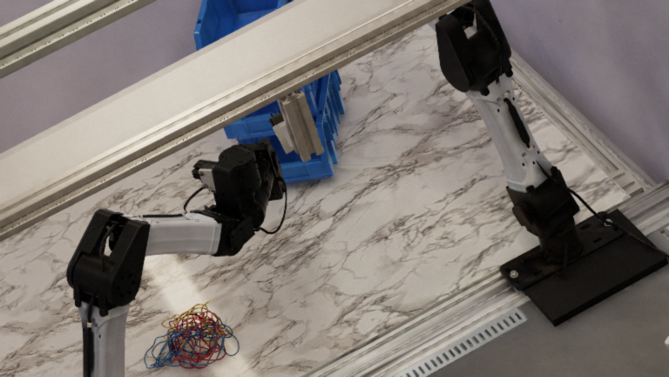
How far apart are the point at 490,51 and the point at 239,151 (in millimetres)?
421

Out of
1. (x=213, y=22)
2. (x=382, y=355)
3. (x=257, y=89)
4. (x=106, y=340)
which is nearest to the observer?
(x=257, y=89)

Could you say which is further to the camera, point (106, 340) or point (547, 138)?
point (547, 138)

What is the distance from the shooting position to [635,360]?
3.182 m

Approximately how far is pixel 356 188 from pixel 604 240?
491 mm

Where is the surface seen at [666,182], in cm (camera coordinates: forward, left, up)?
(345.3, -54.3, 0.9)

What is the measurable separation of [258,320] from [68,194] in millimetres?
940

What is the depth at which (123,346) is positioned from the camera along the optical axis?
312.8cm

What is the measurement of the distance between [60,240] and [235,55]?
46.33 inches

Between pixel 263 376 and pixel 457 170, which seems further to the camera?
pixel 457 170

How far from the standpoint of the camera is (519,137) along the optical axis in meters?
3.245

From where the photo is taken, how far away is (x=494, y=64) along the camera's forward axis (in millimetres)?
3192

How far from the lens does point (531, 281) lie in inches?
131.49

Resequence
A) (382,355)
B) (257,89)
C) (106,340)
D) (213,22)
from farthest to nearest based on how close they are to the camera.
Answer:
1. (213,22)
2. (382,355)
3. (106,340)
4. (257,89)

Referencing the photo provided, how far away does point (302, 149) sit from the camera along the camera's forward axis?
2680mm

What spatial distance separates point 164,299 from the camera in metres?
3.567

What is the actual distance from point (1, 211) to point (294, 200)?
3.805ft

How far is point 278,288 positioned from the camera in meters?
3.511

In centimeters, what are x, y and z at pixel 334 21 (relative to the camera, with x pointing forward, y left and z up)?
(269.5, 0.1, 21.3)

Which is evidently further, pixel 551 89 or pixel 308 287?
pixel 551 89

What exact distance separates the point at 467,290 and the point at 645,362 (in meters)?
0.348

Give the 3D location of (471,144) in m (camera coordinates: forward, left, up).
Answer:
(3.653, -0.237, 0.076)

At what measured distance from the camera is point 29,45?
8.091 feet
